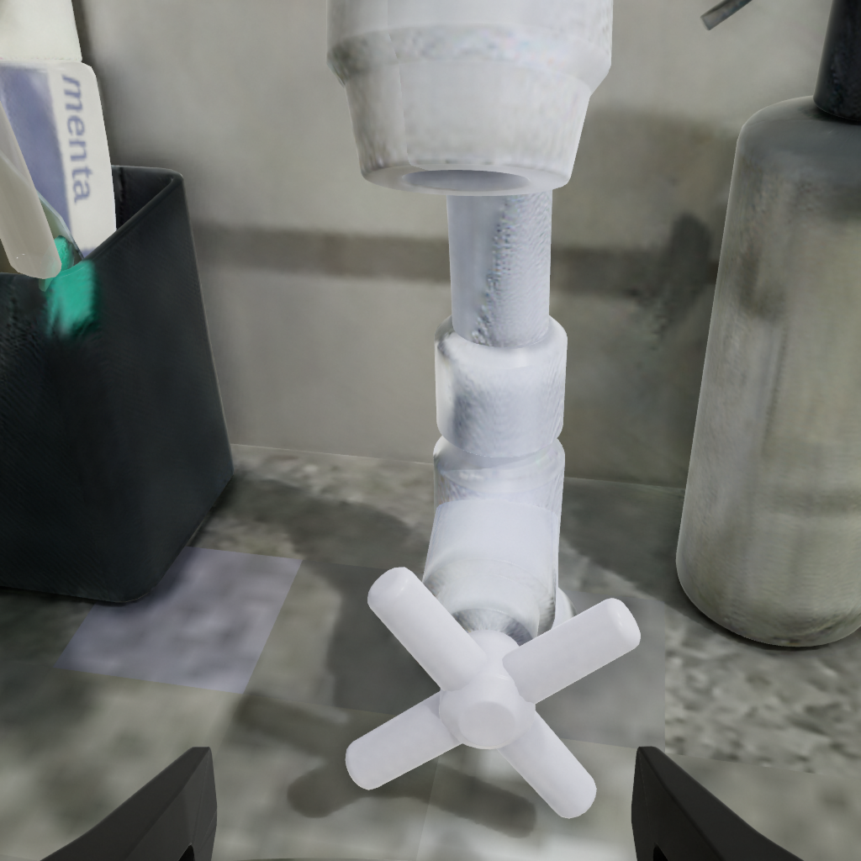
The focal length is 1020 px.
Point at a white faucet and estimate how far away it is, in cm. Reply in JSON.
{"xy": [492, 439], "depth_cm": 20.2}
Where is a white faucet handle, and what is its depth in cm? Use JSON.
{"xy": [481, 717], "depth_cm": 17.5}
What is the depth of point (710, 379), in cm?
22.8
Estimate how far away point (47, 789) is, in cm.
21.5
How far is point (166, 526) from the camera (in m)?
0.265
